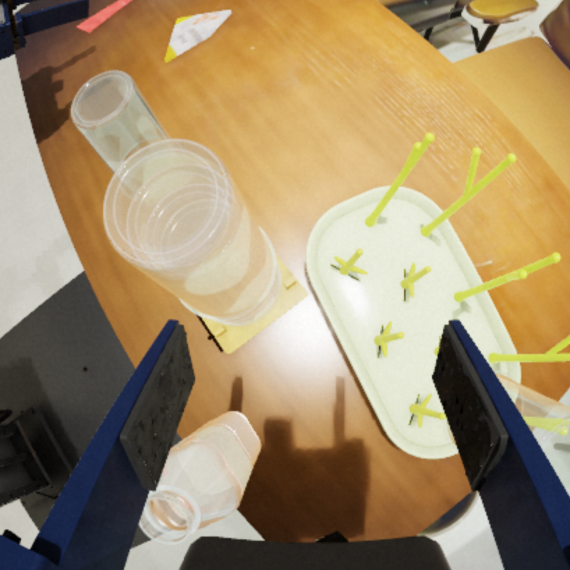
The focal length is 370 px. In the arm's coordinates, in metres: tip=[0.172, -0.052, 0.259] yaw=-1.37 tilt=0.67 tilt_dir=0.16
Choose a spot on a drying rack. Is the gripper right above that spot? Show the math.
Drying rack: at (372, 265)
Where the gripper would land: (304, 352)
Gap right in the image ≈ 0.071 m
Gap up in the image ≈ 0.090 m
Image right, in the arm's axes = (cos(yaw), sin(yaw)) = (cos(-1.37), sin(-1.37)) = (0.199, -0.980)
Image up, in the arm's axes = (-sin(yaw), cos(yaw)) = (0.980, 0.199)
Move = gap right × image right + gap up × image up = 0.071 × (0.199, -0.980) + 0.090 × (0.980, 0.199) = (0.102, -0.052) m
Goal = tip + move = (0.172, -0.052) + (0.102, -0.052) = (0.274, -0.104) m
Length of the move = √(0.102² + (-0.052)²) = 0.114 m
Lined up (within 0.02 m)? 0.114 ≥ 0.02, so no
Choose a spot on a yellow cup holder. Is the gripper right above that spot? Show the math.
Yellow cup holder: at (233, 335)
Where the gripper would land: (304, 352)
Gap right in the image ≈ -0.075 m
Gap up in the image ≈ 0.016 m
Image right, in the arm's axes = (cos(yaw), sin(yaw)) = (cos(-1.37), sin(-1.37)) = (0.199, -0.980)
Image up, in the arm's axes = (-sin(yaw), cos(yaw)) = (0.980, 0.199)
Move = gap right × image right + gap up × image up = -0.075 × (0.199, -0.980) + 0.016 × (0.980, 0.199) = (0.001, 0.077) m
Goal = tip + move = (0.172, -0.052) + (0.001, 0.077) = (0.173, 0.025) m
Length of the move = √(0.001² + 0.077²) = 0.077 m
Lined up (within 0.02 m)? 0.077 ≥ 0.02, so no
